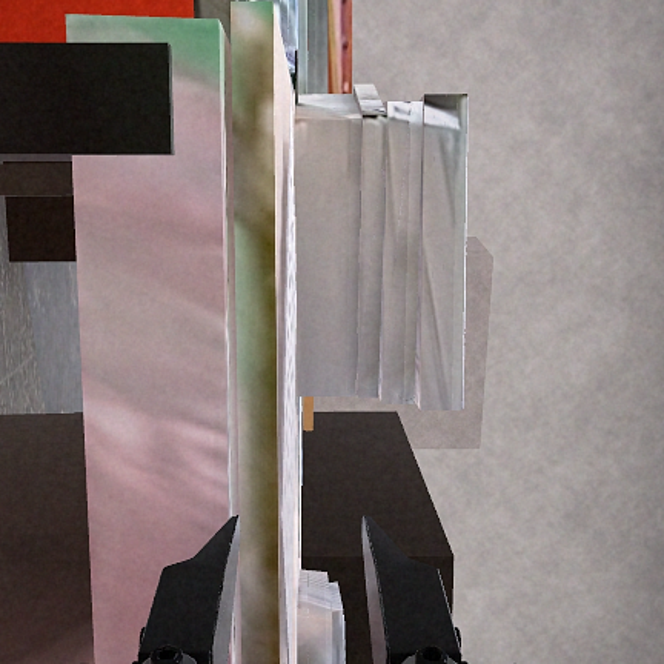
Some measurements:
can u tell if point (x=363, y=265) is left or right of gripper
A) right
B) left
A) right
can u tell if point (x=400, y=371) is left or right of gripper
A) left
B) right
B) right
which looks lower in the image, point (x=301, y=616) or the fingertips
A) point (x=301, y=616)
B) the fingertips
A) point (x=301, y=616)
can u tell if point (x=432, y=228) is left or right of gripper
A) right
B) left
A) right
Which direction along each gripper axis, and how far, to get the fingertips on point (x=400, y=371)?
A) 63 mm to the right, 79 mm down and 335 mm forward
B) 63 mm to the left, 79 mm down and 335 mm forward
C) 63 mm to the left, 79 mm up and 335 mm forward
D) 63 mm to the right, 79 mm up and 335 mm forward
A) 63 mm to the right, 79 mm down and 335 mm forward
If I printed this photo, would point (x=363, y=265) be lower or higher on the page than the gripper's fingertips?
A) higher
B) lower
A) higher
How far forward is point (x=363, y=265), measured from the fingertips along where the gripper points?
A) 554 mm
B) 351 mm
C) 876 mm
B) 351 mm
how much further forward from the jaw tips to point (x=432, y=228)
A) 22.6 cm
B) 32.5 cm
B) 32.5 cm
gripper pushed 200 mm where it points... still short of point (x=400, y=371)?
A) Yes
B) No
A) Yes
